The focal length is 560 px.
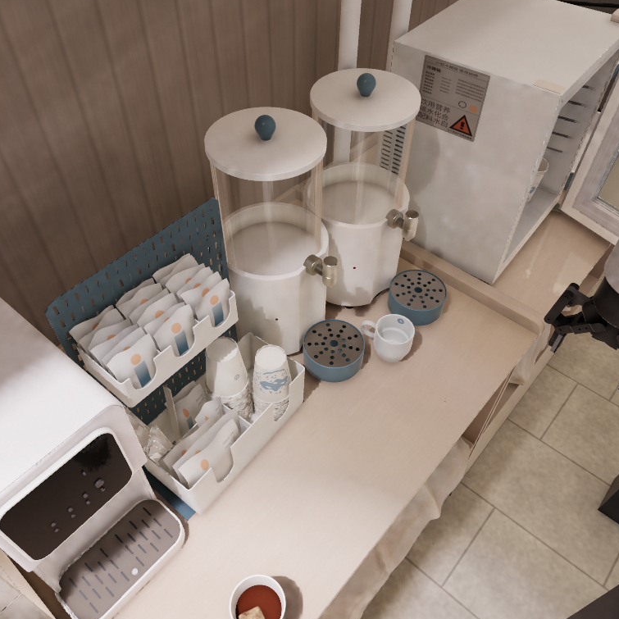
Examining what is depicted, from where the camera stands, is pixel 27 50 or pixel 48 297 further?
pixel 48 297

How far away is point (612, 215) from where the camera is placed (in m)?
1.305

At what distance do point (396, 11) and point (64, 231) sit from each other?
0.719 meters

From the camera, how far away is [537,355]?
1731mm

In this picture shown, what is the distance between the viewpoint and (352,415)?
103.1 cm

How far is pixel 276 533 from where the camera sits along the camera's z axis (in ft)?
2.919

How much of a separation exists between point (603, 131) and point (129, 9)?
3.226ft

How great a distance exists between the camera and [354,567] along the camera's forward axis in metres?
0.857

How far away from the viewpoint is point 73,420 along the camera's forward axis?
2.037 feet

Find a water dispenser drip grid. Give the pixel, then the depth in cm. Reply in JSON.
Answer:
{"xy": [138, 513], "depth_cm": 87.9}

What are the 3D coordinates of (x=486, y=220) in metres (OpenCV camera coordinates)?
(0.360, -0.182, 1.141)

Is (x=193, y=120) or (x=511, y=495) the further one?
(x=511, y=495)

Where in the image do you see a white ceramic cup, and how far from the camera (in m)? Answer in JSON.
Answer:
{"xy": [399, 343], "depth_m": 1.047}

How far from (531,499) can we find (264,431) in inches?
49.79

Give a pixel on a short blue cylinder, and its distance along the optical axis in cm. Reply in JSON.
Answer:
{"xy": [412, 315], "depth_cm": 114.7}

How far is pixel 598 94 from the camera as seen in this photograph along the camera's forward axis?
119.0 centimetres

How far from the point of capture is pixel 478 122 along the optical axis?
1.022m

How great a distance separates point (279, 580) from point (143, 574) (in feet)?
0.659

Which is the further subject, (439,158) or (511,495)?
(511,495)

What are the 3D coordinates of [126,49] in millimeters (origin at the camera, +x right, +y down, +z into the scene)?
(-288, -409, 880)
